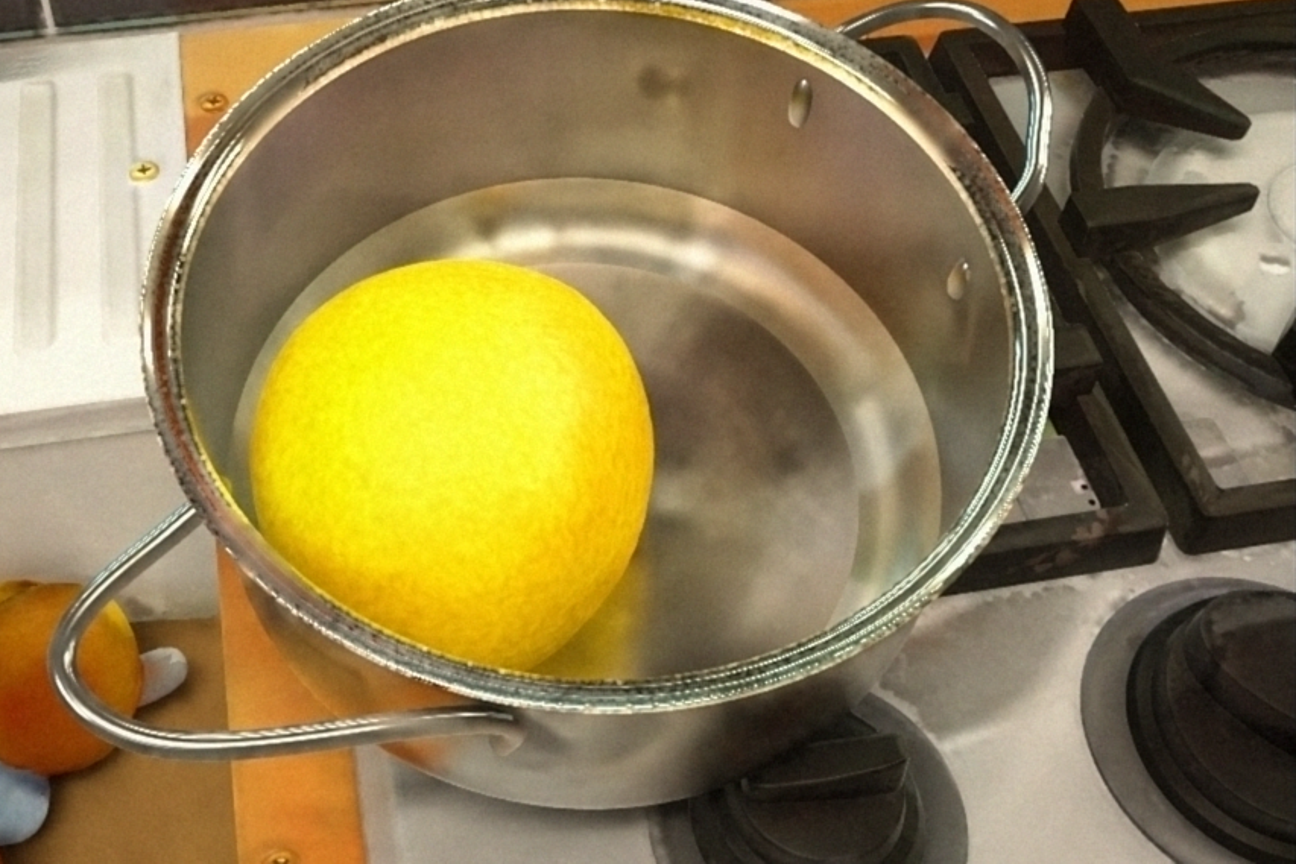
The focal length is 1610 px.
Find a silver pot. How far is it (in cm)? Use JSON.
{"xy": [546, 104], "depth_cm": 28.3}
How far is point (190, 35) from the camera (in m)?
0.406
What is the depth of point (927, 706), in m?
0.270
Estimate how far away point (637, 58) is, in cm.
27.4
